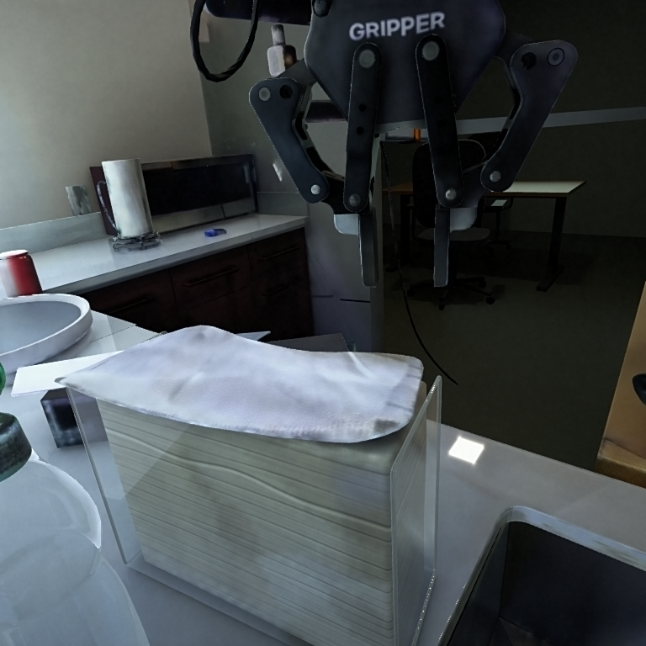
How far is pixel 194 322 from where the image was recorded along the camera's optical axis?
5.340 feet

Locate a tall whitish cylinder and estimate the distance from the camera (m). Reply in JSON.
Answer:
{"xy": [129, 207], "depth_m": 1.523}

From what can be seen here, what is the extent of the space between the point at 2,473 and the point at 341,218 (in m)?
0.178

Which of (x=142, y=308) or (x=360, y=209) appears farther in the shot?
(x=142, y=308)

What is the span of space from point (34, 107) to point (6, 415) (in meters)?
1.872

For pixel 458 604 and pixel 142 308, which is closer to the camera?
pixel 458 604

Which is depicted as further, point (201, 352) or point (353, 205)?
point (201, 352)

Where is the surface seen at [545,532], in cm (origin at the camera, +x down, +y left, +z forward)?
(18.8, -20.0, 40.2)

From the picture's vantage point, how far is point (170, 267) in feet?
4.855

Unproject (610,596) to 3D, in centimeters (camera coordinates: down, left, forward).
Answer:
(23.6, -24.8, 38.6)

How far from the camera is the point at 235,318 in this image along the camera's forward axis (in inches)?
70.23

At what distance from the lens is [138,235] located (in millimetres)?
1564

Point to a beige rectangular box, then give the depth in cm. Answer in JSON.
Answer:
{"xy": [256, 515], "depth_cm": 26.7}

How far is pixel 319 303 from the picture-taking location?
7.102 feet

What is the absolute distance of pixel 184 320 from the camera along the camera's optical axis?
1.590 meters

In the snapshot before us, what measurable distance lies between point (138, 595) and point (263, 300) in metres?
1.583

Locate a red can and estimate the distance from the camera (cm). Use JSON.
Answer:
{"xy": [13, 269], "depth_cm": 92.0}

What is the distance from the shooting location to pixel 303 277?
2083 millimetres

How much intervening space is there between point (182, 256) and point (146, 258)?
0.376 ft

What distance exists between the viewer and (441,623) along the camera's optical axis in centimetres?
31.3

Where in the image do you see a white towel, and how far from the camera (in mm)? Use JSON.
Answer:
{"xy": [225, 394], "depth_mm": 278}
